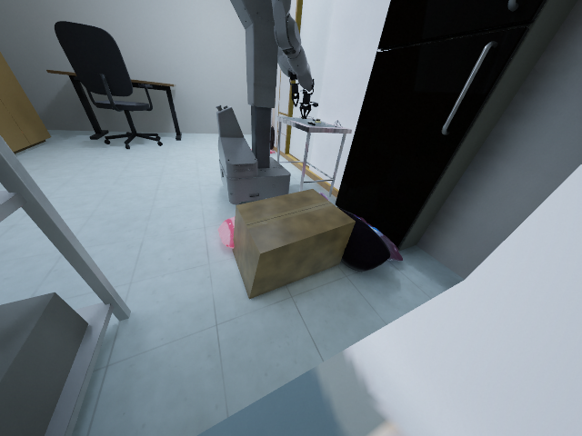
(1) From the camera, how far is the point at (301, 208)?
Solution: 923 mm
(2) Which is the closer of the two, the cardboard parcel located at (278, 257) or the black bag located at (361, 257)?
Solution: The cardboard parcel
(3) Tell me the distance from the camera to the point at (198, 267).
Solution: 901 mm
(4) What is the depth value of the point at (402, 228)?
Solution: 1045 mm
